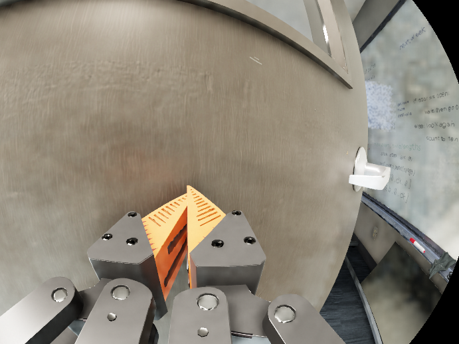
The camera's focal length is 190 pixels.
Operator question: is the spot at pixel (328, 258) to the gripper's left in this view? Yes or no? No
In the image, to point at the spot at pixel (173, 12), up or down for the end effector? Up
You're looking through the wrist camera. How would you move to aim straight at the spot at pixel (192, 48)? Right 2 mm, up 98 mm
Based on this wrist cam shot, is the spot at pixel (173, 12) left of where the TCP is now? Yes or no? Yes
How far past the fingertips, in the pointing direction, is the spot at pixel (173, 12)? 19 mm
How deep is the spot at pixel (328, 258) relative to the fingertips, in the gripper's pointing direction? 114 mm
With 48 mm more along my pointing direction, would I still be short of the spot at pixel (192, 48)? Yes or no? No
